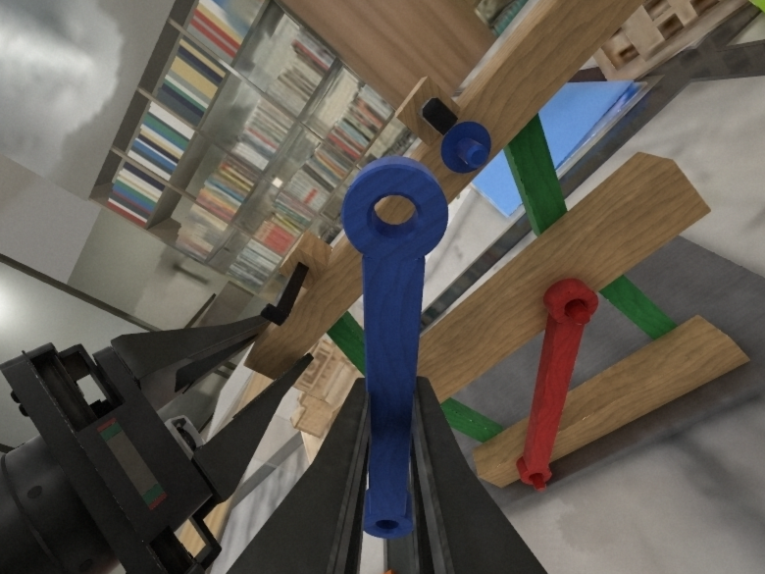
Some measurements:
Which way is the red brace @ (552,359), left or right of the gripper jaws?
Right, no doubt.
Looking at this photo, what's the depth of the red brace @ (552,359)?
Roughly 161 millimeters.
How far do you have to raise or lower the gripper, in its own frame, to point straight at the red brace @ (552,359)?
Move 43 millimeters down.
